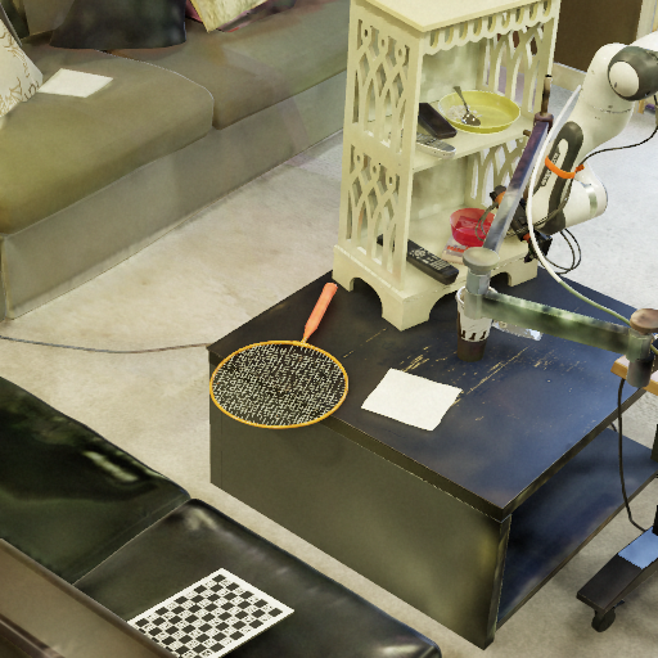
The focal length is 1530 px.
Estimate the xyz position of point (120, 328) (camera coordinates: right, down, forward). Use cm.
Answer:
(-56.2, -0.2, 411.9)

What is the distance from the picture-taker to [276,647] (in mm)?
2671

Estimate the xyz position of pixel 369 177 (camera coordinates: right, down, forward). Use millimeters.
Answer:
(94, -349, 3541)

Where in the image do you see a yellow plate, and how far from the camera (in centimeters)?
(485, 104), 353.8 centimeters

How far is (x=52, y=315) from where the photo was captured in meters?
4.152

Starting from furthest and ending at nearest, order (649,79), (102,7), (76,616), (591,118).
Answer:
(102,7), (591,118), (649,79), (76,616)

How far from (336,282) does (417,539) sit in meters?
0.718

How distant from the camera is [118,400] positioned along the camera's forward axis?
3860 mm

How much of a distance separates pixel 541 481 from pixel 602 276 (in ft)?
4.762

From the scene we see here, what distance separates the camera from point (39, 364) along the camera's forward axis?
156.21 inches

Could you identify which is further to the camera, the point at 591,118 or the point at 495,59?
the point at 495,59

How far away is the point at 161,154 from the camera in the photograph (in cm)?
433.6

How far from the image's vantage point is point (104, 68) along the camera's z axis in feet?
14.815

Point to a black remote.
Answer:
(426,262)

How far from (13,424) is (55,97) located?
4.933ft

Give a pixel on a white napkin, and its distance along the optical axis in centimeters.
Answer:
[408,402], 325.4 centimeters

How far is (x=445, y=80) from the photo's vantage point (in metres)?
3.536

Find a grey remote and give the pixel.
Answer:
(426, 145)

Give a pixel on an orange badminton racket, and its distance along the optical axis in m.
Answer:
(324, 302), 3.509 m

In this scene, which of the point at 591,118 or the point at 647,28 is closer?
the point at 591,118

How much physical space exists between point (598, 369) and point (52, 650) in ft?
5.307

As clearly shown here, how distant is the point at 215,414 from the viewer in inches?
137.13
